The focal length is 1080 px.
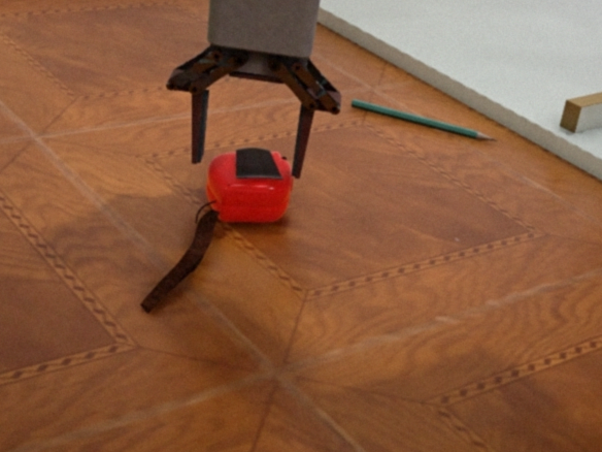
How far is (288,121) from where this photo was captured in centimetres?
110.7

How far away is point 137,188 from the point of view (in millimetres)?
933

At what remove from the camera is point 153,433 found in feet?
2.138

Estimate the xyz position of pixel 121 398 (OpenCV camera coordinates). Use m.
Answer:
(-0.113, 0.108, 0.677)

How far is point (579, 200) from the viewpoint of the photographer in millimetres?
1027

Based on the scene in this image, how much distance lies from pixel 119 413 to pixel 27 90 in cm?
52.1

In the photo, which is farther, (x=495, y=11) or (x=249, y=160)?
(x=495, y=11)

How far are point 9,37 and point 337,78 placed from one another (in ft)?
1.214

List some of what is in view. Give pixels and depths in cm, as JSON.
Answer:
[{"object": "red tape measure", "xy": [231, 185], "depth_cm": 88.5}, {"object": "green pencil", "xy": [381, 109], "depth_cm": 115.1}, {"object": "beige wooden strip", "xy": [574, 121], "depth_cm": 112.0}]

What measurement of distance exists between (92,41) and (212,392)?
0.655m

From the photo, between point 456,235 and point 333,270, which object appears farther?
point 456,235

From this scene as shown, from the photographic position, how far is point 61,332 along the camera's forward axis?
28.81 inches

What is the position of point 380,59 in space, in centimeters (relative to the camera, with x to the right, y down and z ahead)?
(9.7, -20.2, 131.5)

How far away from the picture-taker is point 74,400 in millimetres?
670

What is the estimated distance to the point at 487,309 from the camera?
0.829 meters

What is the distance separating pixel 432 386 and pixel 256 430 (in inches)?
5.30

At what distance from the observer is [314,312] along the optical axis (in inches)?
31.28

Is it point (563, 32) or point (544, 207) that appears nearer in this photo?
point (544, 207)
